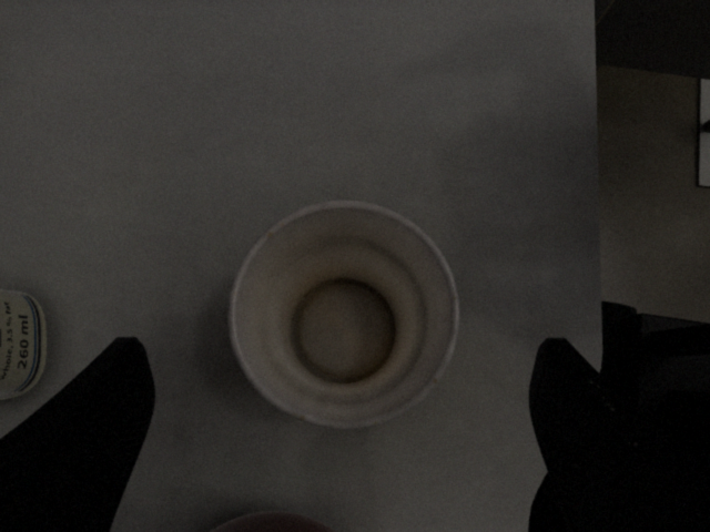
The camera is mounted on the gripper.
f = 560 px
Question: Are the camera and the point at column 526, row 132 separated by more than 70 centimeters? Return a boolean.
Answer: False

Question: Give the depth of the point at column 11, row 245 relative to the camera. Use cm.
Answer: 26.5 centimeters.

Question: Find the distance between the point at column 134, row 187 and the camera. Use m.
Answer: 0.272 meters.

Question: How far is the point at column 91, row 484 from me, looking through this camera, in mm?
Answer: 112 millimeters.

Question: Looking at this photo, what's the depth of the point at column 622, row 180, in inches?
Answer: 42.4 inches.

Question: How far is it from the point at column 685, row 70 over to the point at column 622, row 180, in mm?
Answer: 240 millimeters.

